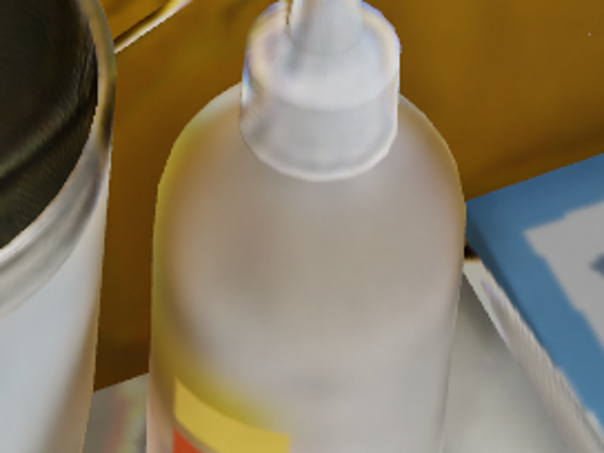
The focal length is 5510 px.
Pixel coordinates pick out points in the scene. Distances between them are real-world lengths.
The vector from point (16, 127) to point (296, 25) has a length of 1.9 inches.
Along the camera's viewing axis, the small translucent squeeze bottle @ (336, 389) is 34.4 inches out.
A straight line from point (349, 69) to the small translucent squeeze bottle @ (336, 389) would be 2.3 inches long.
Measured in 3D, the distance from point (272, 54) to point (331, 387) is 2.4 inches.
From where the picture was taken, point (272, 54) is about 33.2 inches away.
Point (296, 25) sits 33.0 inches from the camera.
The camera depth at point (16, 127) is 32.2 inches.
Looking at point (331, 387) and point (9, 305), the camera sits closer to point (9, 305).
